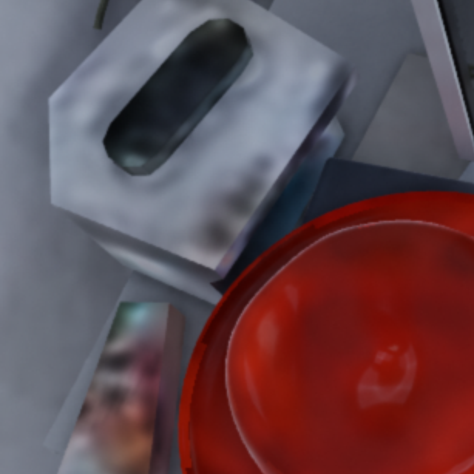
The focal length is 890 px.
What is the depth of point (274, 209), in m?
0.587
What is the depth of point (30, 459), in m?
0.723
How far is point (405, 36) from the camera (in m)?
0.677
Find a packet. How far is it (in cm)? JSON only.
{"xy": [132, 442], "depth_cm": 54.2}
